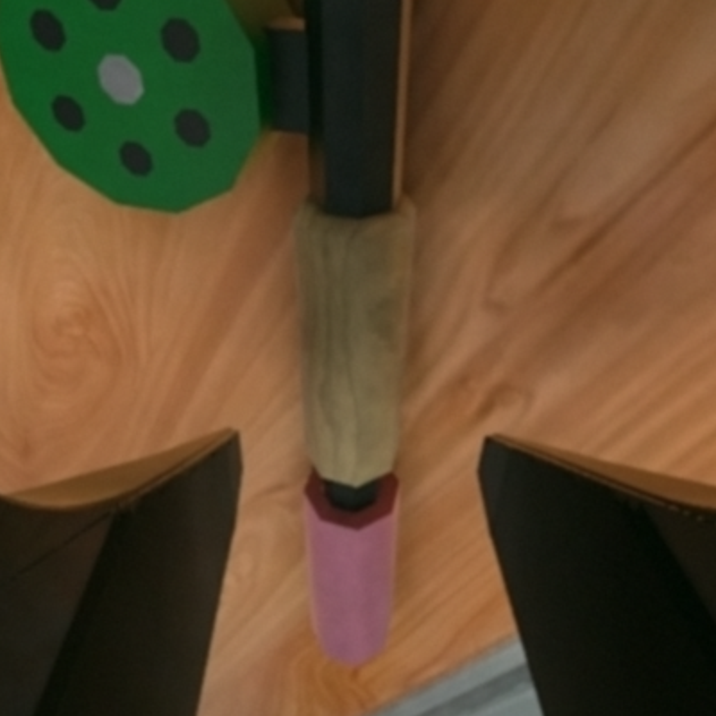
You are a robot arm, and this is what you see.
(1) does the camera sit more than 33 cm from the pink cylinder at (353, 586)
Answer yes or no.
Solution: No.
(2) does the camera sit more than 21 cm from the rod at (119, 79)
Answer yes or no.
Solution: No.
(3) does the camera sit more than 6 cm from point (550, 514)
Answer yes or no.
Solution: Yes.
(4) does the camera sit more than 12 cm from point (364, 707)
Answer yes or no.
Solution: Yes.
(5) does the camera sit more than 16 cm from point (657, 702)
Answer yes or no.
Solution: No.
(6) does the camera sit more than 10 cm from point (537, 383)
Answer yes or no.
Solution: Yes.
